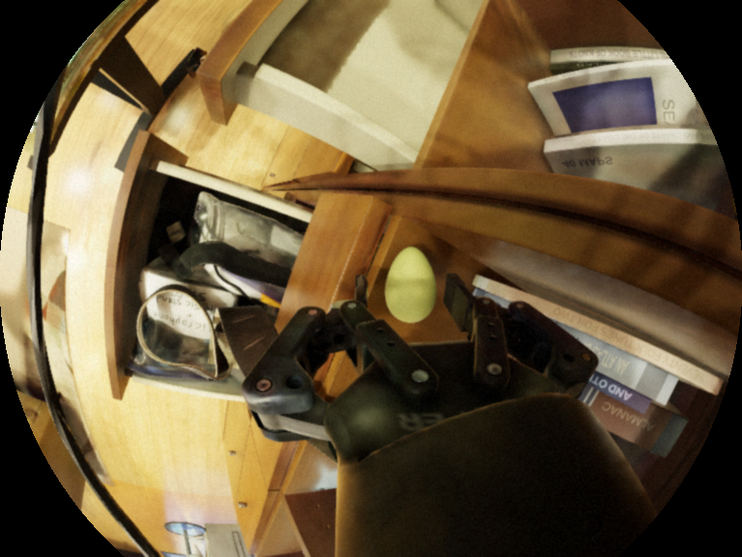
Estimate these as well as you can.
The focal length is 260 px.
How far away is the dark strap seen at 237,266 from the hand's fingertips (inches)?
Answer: 7.6 inches
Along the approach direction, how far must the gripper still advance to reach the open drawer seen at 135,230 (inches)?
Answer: 3.1 inches
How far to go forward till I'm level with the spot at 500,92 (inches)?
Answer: 3.4 inches
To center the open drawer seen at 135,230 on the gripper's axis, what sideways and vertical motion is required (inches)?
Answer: left by 12.1 inches / up by 1.6 inches
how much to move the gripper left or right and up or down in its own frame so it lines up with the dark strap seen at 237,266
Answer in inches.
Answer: left by 6.6 inches / down by 0.7 inches
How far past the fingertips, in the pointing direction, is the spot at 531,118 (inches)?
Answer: 4.6 inches
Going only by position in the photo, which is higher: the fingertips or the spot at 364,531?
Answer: the fingertips
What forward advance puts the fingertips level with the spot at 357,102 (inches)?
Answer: 5.0 inches
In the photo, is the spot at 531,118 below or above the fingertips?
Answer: above
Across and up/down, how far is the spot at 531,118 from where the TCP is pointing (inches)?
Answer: right by 6.8 inches / up by 6.3 inches
